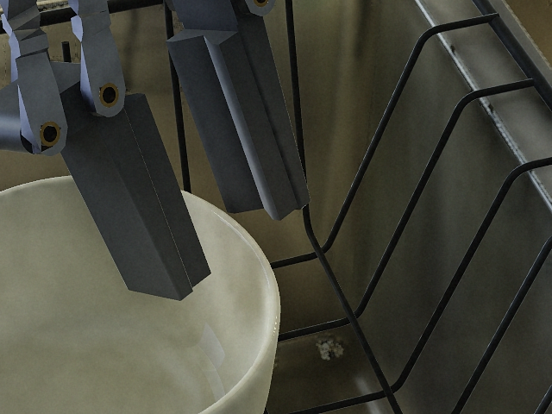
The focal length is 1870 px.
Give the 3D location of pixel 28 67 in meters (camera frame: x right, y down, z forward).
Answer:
(-0.058, -0.033, 0.441)

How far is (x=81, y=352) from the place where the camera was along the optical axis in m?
0.533

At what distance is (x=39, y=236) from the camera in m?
0.520

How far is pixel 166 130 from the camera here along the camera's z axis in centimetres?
58.8

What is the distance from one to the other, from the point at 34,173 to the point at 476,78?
0.146m

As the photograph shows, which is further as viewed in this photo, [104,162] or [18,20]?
[104,162]

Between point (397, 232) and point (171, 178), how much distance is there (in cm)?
8.7

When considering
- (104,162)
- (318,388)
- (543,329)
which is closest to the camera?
(104,162)

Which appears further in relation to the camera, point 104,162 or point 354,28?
point 354,28

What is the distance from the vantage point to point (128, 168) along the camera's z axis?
46.8cm

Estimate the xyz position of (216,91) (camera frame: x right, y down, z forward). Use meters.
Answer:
(-0.016, -0.031, 0.504)

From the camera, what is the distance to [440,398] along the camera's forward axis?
59.5cm

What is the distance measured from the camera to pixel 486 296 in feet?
1.774

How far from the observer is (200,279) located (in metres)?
0.490

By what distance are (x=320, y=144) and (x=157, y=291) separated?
5.40 inches

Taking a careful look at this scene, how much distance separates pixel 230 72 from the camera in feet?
1.609

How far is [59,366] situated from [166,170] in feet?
0.269
